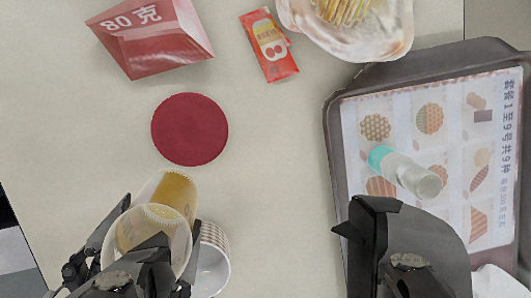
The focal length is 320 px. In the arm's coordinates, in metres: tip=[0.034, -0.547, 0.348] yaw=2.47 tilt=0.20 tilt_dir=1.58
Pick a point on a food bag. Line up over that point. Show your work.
Food bag: at (384, 39)
Spot straight below the gripper: (233, 124)
Offset right in the image ≈ 0.155 m
Offset up in the image ≈ 0.096 m
Image right, in the arm's axes = (cos(yaw), sin(yaw)) = (cos(2.47), sin(2.47)) = (-0.783, 0.622)
Image up, in the arm's axes = (-sin(yaw), cos(yaw)) = (-0.622, -0.783)
Move = offset right × image right + offset up × image up = 0.155 × (-0.783, 0.622) + 0.096 × (-0.622, -0.783) = (-0.181, 0.021) m
Target = tip + move = (0.034, -0.547) + (-0.181, 0.021) = (-0.147, -0.526) m
Length of the move = √((-0.181)² + 0.021²) = 0.182 m
Lined up before moving (within 0.02 m)? 0.182 ≥ 0.02, so no
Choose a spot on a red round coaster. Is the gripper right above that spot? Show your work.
Red round coaster: at (192, 140)
Spot straight below the gripper: (233, 124)
Offset right in the image ≈ -0.051 m
Offset up in the image ≈ -0.018 m
Image right, in the arm's axes = (cos(yaw), sin(yaw)) = (cos(2.47), sin(2.47)) = (-0.783, 0.622)
Image up, in the arm's axes = (-sin(yaw), cos(yaw)) = (-0.622, -0.783)
Move = offset right × image right + offset up × image up = -0.051 × (-0.783, 0.622) + (-0.018) × (-0.622, -0.783) = (0.051, -0.018) m
Target = tip + move = (0.034, -0.547) + (0.051, -0.018) = (0.085, -0.565) m
Length of the move = √(0.051² + (-0.018)²) = 0.054 m
Lined up (within 0.02 m)? 0.054 ≥ 0.02, so no
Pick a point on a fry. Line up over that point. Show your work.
Fry: at (337, 23)
Spot straight below the gripper: (233, 124)
Offset right in the image ≈ 0.114 m
Offset up in the image ≈ 0.115 m
Image right, in the arm's axes = (cos(yaw), sin(yaw)) = (cos(2.47), sin(2.47)) = (-0.783, 0.622)
Image up, in the arm's axes = (-sin(yaw), cos(yaw)) = (-0.622, -0.783)
Move = offset right × image right + offset up × image up = 0.114 × (-0.783, 0.622) + 0.115 × (-0.622, -0.783) = (-0.161, -0.019) m
Target = tip + move = (0.034, -0.547) + (-0.161, -0.019) = (-0.127, -0.566) m
Length of the move = √((-0.161)² + (-0.019)²) = 0.162 m
Lined up before moving (within 0.02 m)? 0.162 ≥ 0.02, so no
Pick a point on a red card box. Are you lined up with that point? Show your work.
Red card box: at (169, 43)
Spot straight below the gripper: (233, 124)
Offset right in the image ≈ -0.064 m
Offset up in the image ≈ 0.091 m
Image right, in the arm's axes = (cos(yaw), sin(yaw)) = (cos(2.47), sin(2.47)) = (-0.783, 0.622)
Image up, in the arm's axes = (-sin(yaw), cos(yaw)) = (-0.622, -0.783)
Move = offset right × image right + offset up × image up = -0.064 × (-0.783, 0.622) + 0.091 × (-0.622, -0.783) = (-0.006, -0.111) m
Target = tip + move = (0.034, -0.547) + (-0.006, -0.111) = (0.028, -0.658) m
Length of the move = √((-0.006)² + (-0.111)²) = 0.111 m
Lined up (within 0.02 m)? 0.111 ≥ 0.02, so no
